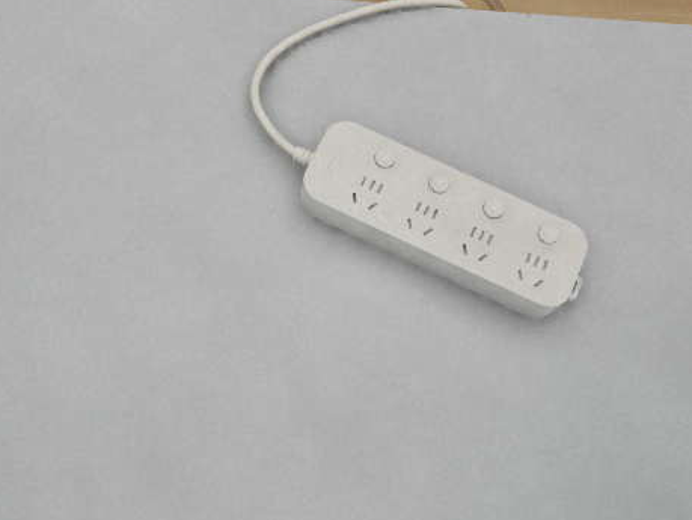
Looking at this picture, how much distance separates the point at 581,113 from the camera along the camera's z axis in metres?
0.624

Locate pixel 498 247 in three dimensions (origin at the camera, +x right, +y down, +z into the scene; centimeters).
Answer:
(10.6, -0.8, 54.1)

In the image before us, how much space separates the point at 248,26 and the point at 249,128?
0.090 m

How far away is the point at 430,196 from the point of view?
548mm

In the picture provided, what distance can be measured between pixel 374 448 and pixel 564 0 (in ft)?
1.381

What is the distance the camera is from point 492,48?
63.5 centimetres

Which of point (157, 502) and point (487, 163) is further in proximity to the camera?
point (487, 163)

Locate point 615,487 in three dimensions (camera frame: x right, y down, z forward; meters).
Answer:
(0.186, 0.157, 0.526)

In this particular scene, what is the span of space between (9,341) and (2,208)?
9.7 cm

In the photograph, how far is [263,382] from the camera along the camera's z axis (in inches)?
20.58

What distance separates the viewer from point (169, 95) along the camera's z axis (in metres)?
0.588

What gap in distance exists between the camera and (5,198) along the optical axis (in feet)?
1.789

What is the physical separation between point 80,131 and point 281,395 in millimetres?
245

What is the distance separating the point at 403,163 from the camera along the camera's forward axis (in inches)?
21.81

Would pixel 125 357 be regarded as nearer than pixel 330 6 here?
Yes

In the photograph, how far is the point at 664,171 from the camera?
615 millimetres

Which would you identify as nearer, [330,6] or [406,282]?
[406,282]
